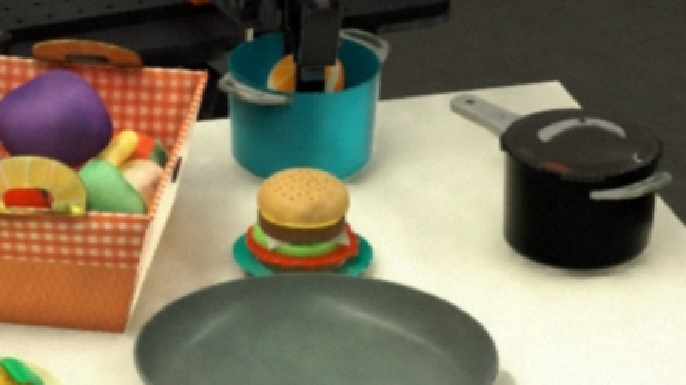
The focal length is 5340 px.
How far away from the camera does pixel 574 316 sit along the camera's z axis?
3774mm

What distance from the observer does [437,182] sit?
13.018ft

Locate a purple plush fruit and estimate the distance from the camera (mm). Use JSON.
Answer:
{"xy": [50, 108], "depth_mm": 3795}

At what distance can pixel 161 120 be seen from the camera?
3.904 metres

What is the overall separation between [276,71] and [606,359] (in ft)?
1.313

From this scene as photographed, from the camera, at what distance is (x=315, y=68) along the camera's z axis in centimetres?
392.4

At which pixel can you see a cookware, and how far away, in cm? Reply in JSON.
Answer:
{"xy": [568, 128], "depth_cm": 382.9}

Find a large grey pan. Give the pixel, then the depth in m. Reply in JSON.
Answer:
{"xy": [352, 381], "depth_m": 3.660}

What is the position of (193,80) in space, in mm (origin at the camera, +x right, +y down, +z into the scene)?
(-109, -82, 3895)

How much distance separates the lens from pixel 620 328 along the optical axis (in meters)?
3.759

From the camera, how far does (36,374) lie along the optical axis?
3.584 metres

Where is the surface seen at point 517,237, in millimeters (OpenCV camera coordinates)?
(125, 33, 3842)

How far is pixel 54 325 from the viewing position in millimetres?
3732

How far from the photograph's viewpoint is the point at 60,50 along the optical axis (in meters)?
3.883

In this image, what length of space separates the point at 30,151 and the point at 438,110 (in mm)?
411

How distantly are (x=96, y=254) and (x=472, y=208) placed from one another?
1.179ft
